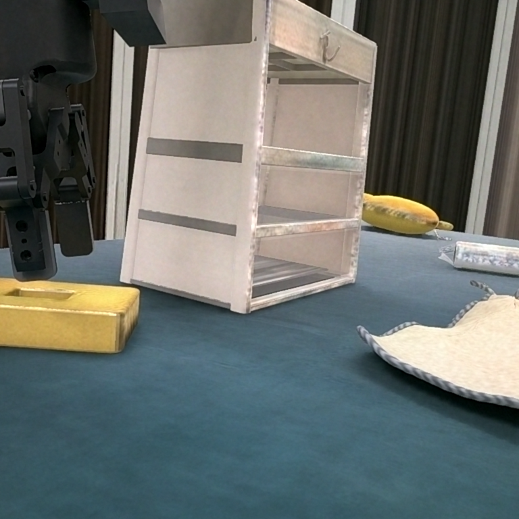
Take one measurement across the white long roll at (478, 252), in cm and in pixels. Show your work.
Physical span ≈ 3.5 cm
Edges: (477, 270), (480, 243)
Span in the image = √((480 − 477)² + (270 − 243)²) = 27 px
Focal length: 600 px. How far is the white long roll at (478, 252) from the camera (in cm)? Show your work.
Depth = focal length × physical span ÷ span in the image = 600 × 3.5 ÷ 27 = 77.8 cm
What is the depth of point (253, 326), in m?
0.438
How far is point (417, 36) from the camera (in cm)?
169.4
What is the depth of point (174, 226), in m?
0.507
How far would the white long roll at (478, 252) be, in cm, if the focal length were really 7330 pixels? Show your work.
Depth = focal length × physical span ÷ span in the image = 7330 × 3.5 ÷ 27 = 950.2 cm
